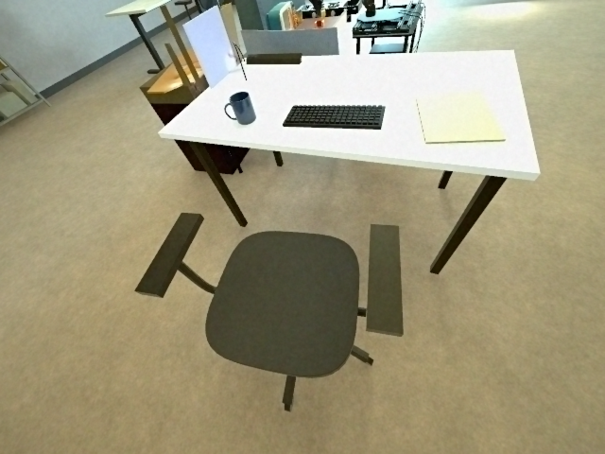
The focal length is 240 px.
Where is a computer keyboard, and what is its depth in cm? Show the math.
Position in the image: (302, 118)
Opposite edges: (286, 117), (383, 117)
Size in the image = 383 - 286 = 97 px
Actual size ≈ 35.1 cm
Depth = focal length * actual size / size in the image = 240 * 35.1 / 97 = 86.8 cm
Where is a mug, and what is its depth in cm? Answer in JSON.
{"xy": [247, 113], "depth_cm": 92.5}
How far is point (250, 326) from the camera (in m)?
0.730
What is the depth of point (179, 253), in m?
0.666
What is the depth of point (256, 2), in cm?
144.9
